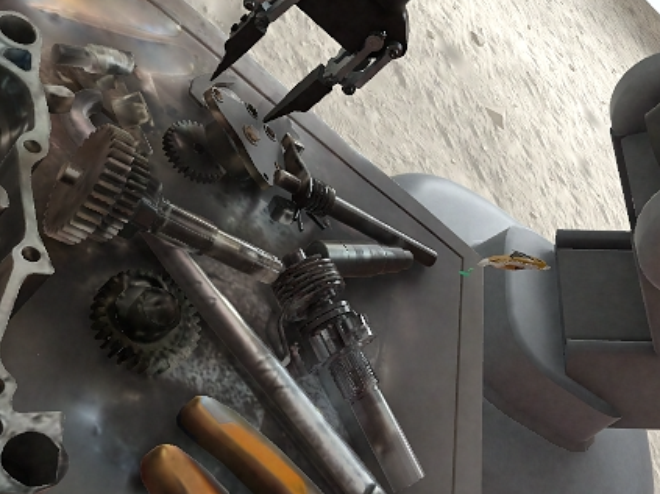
Figure out whether the dark gear at pixel x=131, y=326 or pixel x=490, y=220 is nearer the camera.
(A) pixel x=490, y=220
(B) the dark gear at pixel x=131, y=326
=> B
Distance of the orange handled pliers at pixel x=172, y=490 from the lens?
(A) 59 cm
(B) 23 cm
(C) 37 cm
=> C
Need the farther of the steel gear shaft at pixel x=108, y=197 and pixel x=528, y=312 from the camera.
(A) pixel x=528, y=312
(B) the steel gear shaft at pixel x=108, y=197
=> A
pixel x=659, y=321 further than 170 cm from cam
(A) No
(B) Yes
=> A
How far would I have to move to get from the dark gear at pixel x=131, y=326 to the steel gear shaft at pixel x=108, y=197 in a straight line?
(A) 7 cm
(B) 4 cm
=> A
What is the depth value of pixel x=514, y=240?
(A) 98 cm
(B) 67 cm
(C) 205 cm
(D) 141 cm
=> A
Which one is deeper in the image, the long steel bar at pixel x=308, y=416 or pixel x=31, y=448?
(A) pixel x=31, y=448
(B) the long steel bar at pixel x=308, y=416
=> B
Estimate the distance that separates the orange handled pliers at pixel x=172, y=490 and the long steel bar at pixel x=308, y=416.
(A) 16 cm
(B) 9 cm
=> B
